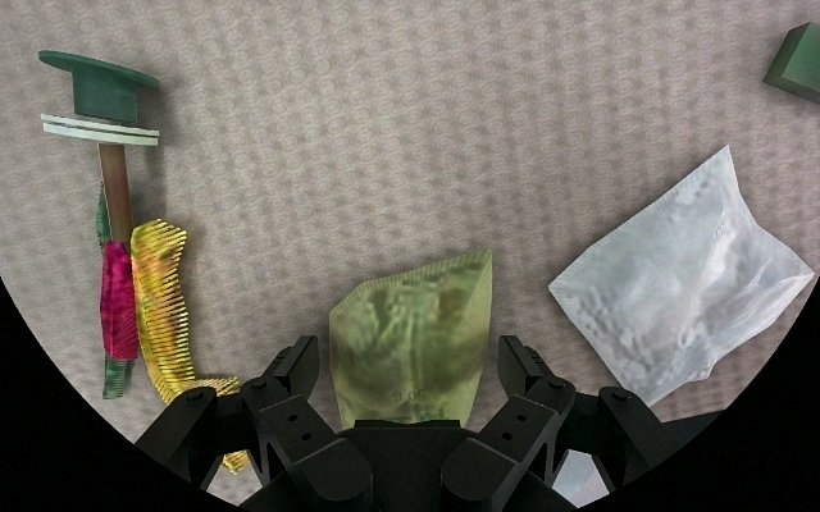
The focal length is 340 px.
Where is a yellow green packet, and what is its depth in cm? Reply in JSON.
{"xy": [387, 338], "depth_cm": 14.3}
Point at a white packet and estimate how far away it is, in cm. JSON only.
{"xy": [682, 274], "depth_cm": 15.3}
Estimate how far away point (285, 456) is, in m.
0.080
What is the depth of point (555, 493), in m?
0.076
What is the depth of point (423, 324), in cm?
14.4
